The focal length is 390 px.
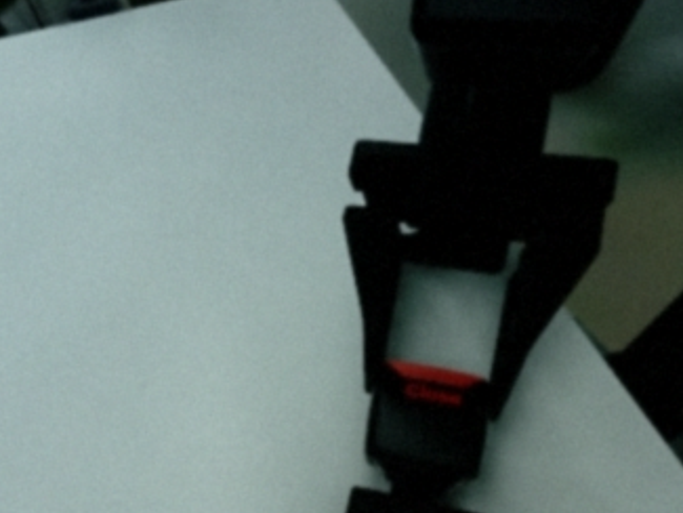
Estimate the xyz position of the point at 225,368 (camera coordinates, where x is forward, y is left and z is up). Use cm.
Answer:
(20.4, 6.0, -6.3)

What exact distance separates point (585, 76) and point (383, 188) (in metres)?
0.117

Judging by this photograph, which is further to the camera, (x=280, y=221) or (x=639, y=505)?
(x=280, y=221)

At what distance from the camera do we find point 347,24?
1.574 ft

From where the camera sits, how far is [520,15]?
0.094 metres

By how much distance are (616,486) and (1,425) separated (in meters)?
0.297

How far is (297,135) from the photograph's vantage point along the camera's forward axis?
1.142 feet

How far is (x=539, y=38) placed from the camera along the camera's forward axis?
0.309 ft

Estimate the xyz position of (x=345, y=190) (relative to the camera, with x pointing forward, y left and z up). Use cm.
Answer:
(29.5, -0.5, 4.1)

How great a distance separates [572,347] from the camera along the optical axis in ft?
0.625

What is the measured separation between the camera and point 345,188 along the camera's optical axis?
297 millimetres

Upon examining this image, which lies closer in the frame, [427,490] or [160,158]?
[427,490]

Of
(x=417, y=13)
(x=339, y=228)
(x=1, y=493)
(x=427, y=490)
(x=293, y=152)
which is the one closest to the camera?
(x=417, y=13)

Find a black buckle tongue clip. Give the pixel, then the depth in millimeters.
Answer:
(415, 438), 141 millimeters

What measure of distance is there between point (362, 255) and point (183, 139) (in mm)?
259

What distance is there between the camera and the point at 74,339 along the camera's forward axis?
0.229m

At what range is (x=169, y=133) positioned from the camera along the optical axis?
37.2 cm

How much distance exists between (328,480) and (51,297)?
0.214 metres
